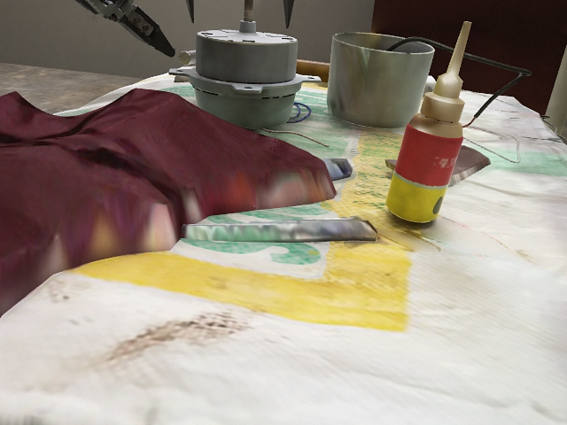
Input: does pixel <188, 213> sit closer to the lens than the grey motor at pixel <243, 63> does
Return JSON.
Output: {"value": true}
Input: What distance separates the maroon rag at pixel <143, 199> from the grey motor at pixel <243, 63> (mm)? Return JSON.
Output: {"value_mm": 245}
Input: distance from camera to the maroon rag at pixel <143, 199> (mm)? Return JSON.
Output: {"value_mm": 287}
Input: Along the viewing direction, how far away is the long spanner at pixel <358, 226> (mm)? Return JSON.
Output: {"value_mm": 327}
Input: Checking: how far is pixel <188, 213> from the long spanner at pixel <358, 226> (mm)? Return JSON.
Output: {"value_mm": 105}
